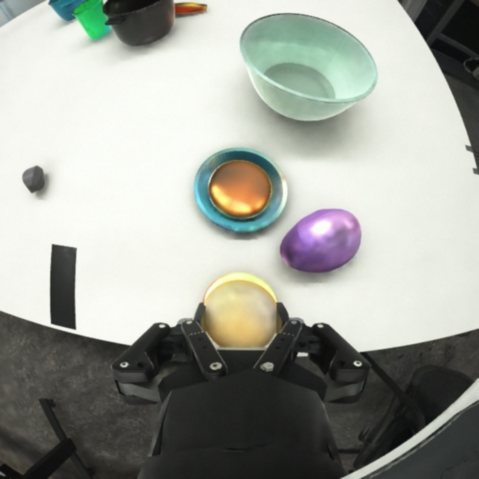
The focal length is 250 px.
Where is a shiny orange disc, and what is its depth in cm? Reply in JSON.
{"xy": [250, 182], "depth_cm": 25.7}
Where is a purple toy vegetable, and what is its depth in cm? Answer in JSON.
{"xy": [312, 236], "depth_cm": 20.9}
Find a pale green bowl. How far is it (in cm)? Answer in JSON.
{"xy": [304, 75], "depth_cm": 29.7}
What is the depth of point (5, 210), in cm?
27.7
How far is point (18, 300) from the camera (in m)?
0.258
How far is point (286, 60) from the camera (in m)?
0.291
